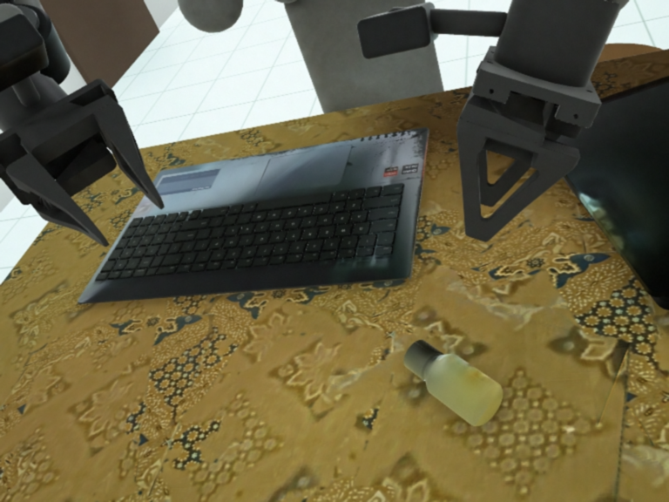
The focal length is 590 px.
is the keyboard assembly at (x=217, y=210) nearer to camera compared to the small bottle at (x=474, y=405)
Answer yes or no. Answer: No
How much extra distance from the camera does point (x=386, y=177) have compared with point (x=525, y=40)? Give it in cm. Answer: 29.7
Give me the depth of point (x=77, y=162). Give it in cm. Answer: 46.4
